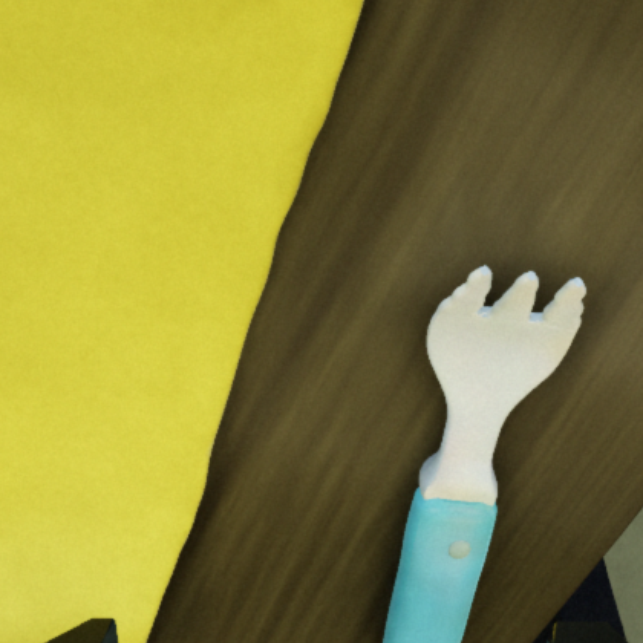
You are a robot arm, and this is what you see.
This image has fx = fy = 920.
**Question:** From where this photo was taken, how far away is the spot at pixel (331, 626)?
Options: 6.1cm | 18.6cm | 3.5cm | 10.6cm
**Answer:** 18.6cm

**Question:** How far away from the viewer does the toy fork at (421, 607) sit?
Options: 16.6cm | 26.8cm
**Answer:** 16.6cm

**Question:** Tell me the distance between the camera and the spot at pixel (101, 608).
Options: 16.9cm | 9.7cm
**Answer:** 16.9cm

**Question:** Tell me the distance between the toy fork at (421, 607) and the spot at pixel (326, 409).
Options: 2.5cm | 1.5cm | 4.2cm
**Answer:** 4.2cm

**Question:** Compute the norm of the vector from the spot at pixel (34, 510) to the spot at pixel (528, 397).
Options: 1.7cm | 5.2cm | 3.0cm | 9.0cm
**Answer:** 9.0cm

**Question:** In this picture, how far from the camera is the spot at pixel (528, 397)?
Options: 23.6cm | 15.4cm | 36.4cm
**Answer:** 15.4cm

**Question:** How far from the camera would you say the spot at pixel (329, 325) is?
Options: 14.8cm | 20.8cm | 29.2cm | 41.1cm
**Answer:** 14.8cm

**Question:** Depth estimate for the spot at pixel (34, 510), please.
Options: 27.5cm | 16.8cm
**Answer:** 16.8cm

